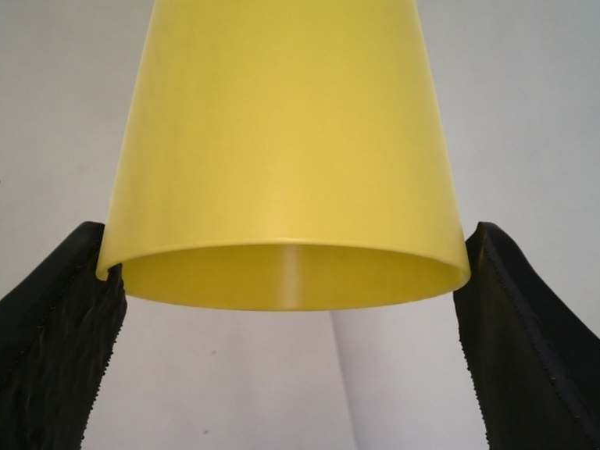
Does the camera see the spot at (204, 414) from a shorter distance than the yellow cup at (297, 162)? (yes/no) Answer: no
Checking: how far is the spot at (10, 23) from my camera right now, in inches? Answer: I'd estimate 13.3 in.
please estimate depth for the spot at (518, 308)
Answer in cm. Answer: About 9.8 cm from the camera.
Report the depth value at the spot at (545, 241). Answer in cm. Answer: 35.4 cm.
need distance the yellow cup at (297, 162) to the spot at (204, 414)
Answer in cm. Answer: The distance is about 32.1 cm.
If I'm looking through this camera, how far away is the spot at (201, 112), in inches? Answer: 4.0 in or so.
